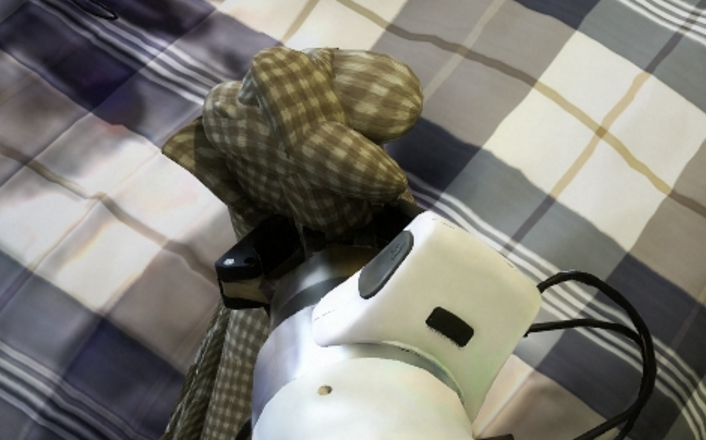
Input: If I'm looking through this camera, how far away is the spot at pixel (673, 60)? Report lengths in centimeters. Digits only.
Output: 88.4
Input: Quick one: depth of the spot at pixel (606, 271)? Report lengths in centimeters. Digits only.
Output: 81.1
Input: Give an estimate of the distance between the checkered towel at pixel (327, 174) and the spot at pixel (460, 98). Report lengths in centimeters. Digits only.
Output: 43.2
Input: Report the point-to-point distance between the spot at pixel (487, 303) and the spot at pixel (673, 60). Report lengths in centimeters. Digits only.
Output: 59.5
Input: what depth is the checkered towel at pixel (327, 174) at
Report lengths in centimeters. Digits only.
Output: 47.0
Input: Tell me the distance from the viewpoint to the spot at pixel (231, 270). Report lengths in centimeters. Digits only.
Output: 49.1
Input: In this image, which is closer: the spot at pixel (487, 303) or the spot at pixel (460, 98)?
Output: spot at pixel (487, 303)
